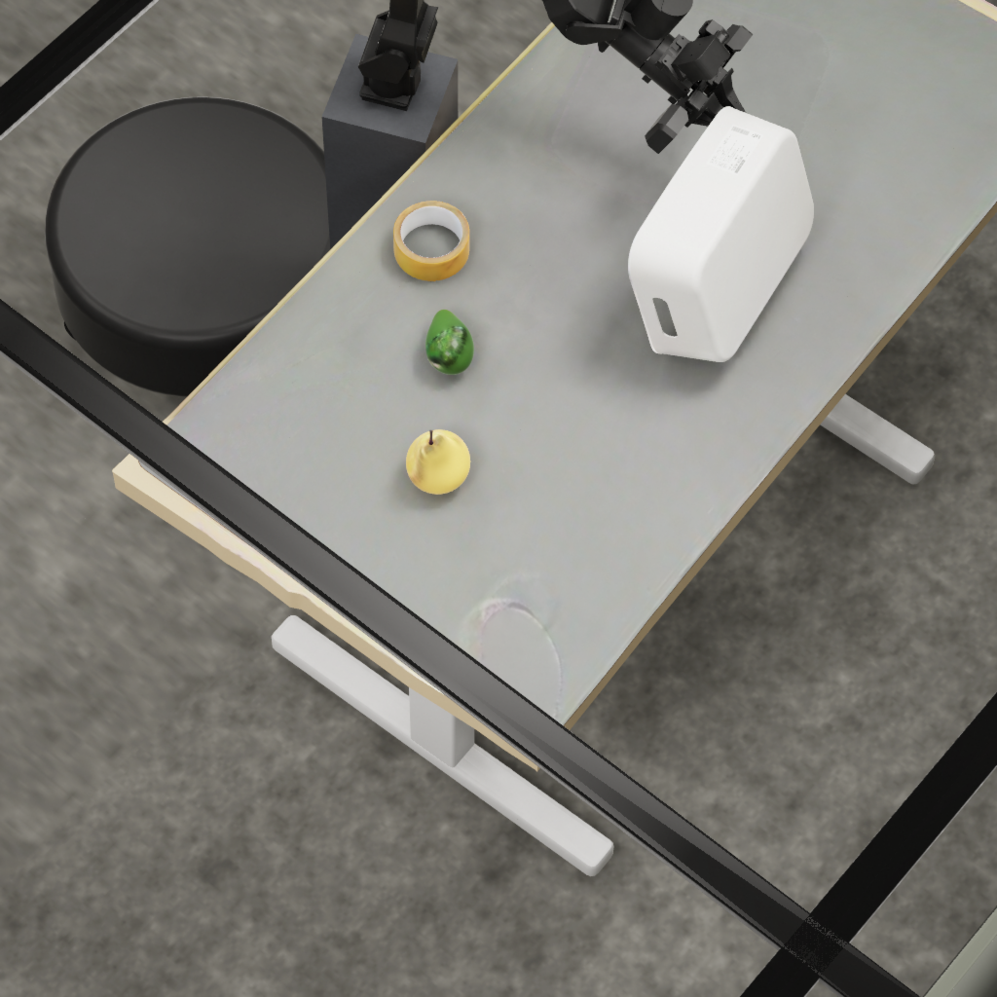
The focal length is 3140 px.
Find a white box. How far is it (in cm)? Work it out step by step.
Position in the image: (711, 246)
Edge pixels: (651, 348), (789, 129)
Span in the image = √((789 - 651)² + (348 - 129)²) = 259 px
True span ≈ 31.0 cm
Distance from the camera = focal length · true span / span in the image = 3140 · 31.0 / 259 = 375.8 cm
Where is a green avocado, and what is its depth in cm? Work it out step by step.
Position in the image: (457, 356)
Edge pixels: (425, 342), (472, 342)
Span in the image = 472 - 425 = 47 px
True span ≈ 5.7 cm
Distance from the camera = focal length · true span / span in the image = 3140 · 5.7 / 47 = 380.8 cm
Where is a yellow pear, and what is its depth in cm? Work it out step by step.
Position in the image: (450, 465)
Edge pixels: (438, 429), (438, 494)
Span in the image = 494 - 429 = 65 px
True span ≈ 7.7 cm
Distance from the camera = focal length · true span / span in the image = 3140 · 7.7 / 65 = 372.0 cm
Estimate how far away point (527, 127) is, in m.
4.033
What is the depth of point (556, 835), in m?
4.342
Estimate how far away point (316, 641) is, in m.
4.485
